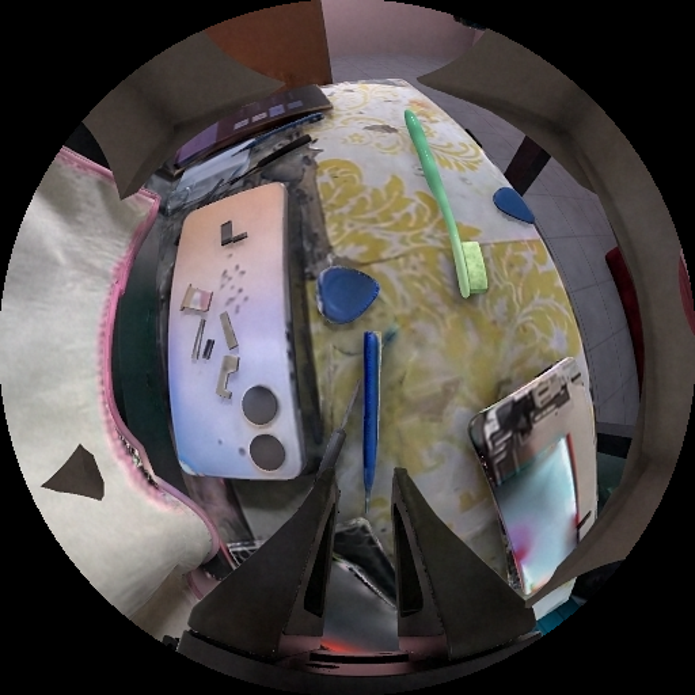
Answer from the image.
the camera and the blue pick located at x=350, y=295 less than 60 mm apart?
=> no
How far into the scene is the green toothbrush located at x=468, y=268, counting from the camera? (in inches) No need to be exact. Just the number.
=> 4
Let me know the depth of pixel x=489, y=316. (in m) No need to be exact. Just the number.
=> 0.11
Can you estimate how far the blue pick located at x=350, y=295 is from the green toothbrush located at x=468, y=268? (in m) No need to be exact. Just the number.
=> 0.06
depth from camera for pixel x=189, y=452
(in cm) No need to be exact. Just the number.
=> 10
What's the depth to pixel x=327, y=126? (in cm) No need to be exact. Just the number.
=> 14
